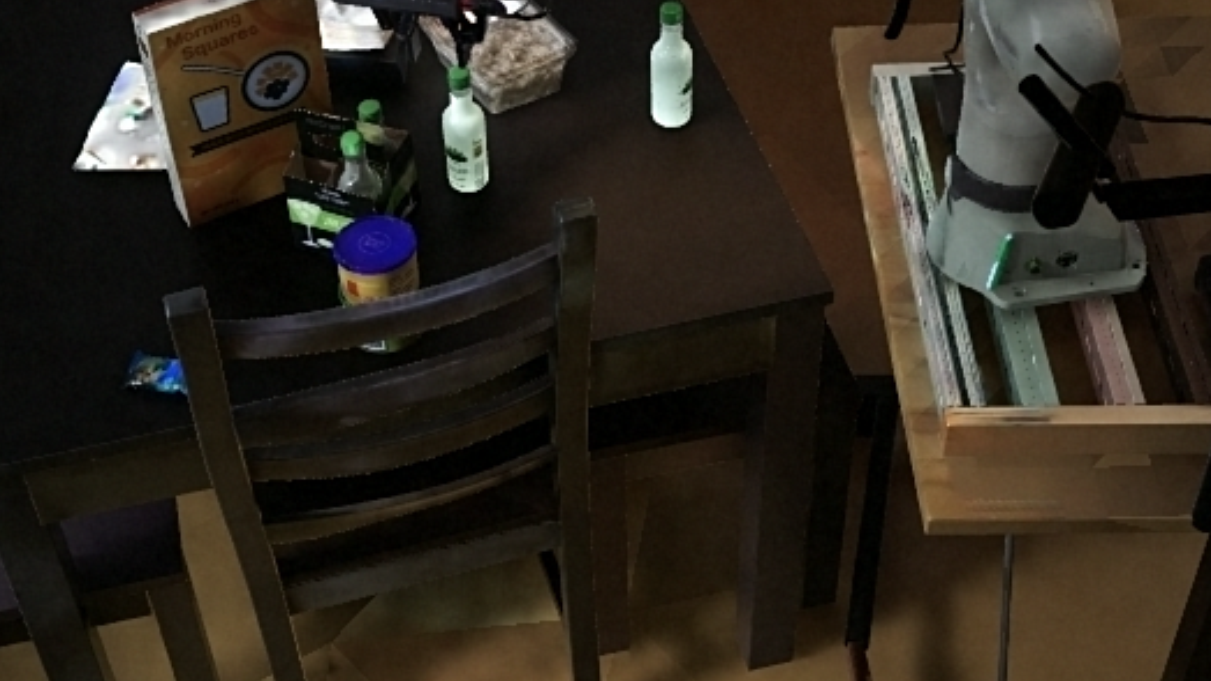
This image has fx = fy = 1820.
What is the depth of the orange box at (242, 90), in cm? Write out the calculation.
Physical span ~ 20.1 cm
Opposite edges: (155, 113), (326, 70)
Apparent span = sqrt((326 - 155)**2 + (113 - 70)**2) = 176 px
Distance = focal length * physical span / apparent span = 1820 * 20.1 / 176 = 207.9 cm
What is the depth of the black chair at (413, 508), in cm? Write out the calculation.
Physical span ~ 40.5 cm
Opposite edges: (235, 551), (588, 467)
Apparent span = sqrt((588 - 235)**2 + (551 - 467)**2) = 363 px
Distance = focal length * physical span / apparent span = 1820 * 40.5 / 363 = 203.1 cm
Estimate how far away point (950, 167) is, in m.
1.887
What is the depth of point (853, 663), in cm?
234.3
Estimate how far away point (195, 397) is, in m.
1.753
